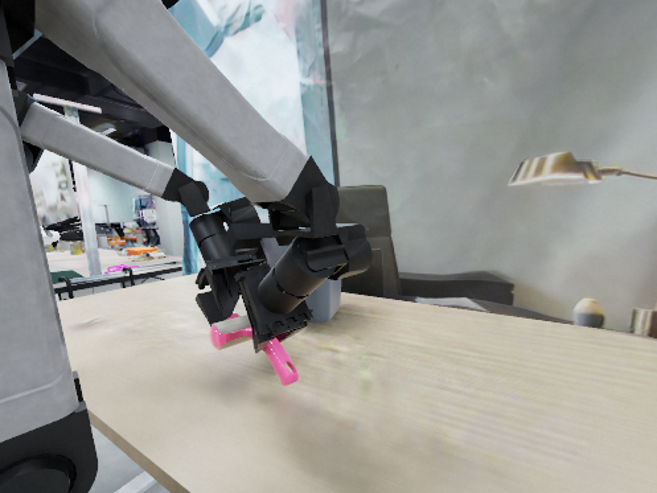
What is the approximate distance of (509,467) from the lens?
27.3 cm

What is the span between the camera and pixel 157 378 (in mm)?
490

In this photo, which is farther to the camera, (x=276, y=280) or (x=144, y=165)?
(x=144, y=165)

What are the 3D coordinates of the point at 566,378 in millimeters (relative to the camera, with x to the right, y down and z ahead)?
(389, 217, 415)

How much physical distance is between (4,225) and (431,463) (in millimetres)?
397

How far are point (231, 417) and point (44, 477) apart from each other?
24.8cm

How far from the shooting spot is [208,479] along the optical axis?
0.290 metres

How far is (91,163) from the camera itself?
1.522ft

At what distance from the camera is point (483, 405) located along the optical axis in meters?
0.369

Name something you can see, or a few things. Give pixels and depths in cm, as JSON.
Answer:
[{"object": "pink lint roller handle", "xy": [272, 348], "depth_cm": 39.9}]

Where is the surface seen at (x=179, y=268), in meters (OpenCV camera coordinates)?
(-0.813, 0.137, 1.616)

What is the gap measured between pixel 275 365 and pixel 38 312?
0.268m

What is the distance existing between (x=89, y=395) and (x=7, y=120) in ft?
1.533

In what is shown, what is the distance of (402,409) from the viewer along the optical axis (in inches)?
14.68

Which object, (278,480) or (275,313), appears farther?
(275,313)

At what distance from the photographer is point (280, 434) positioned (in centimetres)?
34.4

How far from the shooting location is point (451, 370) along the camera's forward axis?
458 millimetres

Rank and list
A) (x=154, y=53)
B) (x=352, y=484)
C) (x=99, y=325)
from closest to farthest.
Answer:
1. (x=154, y=53)
2. (x=352, y=484)
3. (x=99, y=325)
